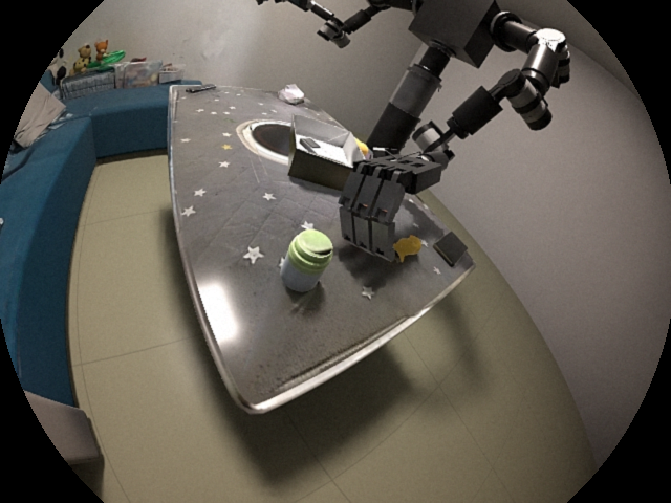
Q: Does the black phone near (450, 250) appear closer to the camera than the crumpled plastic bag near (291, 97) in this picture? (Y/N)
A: Y.
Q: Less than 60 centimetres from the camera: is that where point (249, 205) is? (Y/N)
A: Y.
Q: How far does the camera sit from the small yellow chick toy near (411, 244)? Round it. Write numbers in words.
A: Forty-five centimetres.
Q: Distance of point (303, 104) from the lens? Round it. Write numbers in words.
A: Ninety-six centimetres.
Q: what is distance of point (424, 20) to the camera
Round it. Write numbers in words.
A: Fifty-six centimetres.
